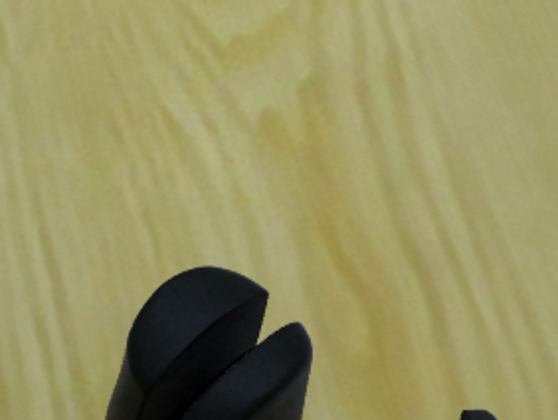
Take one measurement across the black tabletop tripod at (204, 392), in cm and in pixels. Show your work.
True size: about 2.1 cm
Opposite edges: (116, 380), (304, 406)
Size in the image = sqrt((304 - 116)^2 + (406 - 380)^2) = 190 px
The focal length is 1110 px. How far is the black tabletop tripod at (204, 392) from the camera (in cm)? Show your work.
Depth = focal length * true size / size in the image = 1110 * 2.1 / 190 = 12.3 cm
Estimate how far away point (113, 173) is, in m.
0.363
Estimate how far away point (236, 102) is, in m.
0.379
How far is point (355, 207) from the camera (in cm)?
35.5
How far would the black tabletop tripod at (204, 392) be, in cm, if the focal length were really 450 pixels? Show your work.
Depth = focal length * true size / size in the image = 450 * 2.1 / 190 = 5.0 cm
